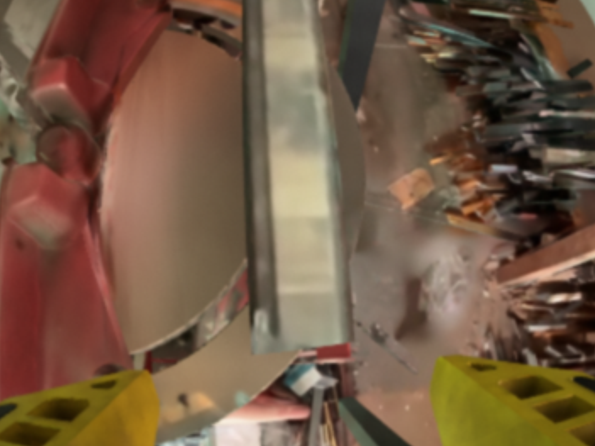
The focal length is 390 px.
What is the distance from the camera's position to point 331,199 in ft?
0.459

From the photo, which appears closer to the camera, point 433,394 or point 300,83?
point 433,394

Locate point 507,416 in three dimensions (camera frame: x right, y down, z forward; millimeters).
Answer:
(38, 34, 58)

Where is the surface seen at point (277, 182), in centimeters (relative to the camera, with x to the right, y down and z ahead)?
(-0.7, -1.5, 14.1)

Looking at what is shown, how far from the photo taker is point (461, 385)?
7.7cm

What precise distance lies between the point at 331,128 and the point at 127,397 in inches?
4.53

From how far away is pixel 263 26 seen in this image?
0.523 feet

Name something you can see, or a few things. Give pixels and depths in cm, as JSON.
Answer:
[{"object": "long grey bar", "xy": [316, 243], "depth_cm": 13.6}]

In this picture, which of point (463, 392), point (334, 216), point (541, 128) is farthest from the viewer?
point (541, 128)

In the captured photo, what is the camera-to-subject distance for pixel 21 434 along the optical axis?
5.4cm

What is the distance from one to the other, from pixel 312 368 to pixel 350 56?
71.8 centimetres

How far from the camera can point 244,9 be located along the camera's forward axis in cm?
16.3

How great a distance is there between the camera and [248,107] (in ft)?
0.489

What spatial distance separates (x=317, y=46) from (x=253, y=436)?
3.013 ft

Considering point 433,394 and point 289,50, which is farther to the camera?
point 289,50

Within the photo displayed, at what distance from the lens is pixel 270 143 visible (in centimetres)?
14.5

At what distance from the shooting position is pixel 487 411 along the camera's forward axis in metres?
0.065

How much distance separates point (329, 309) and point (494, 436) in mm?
75
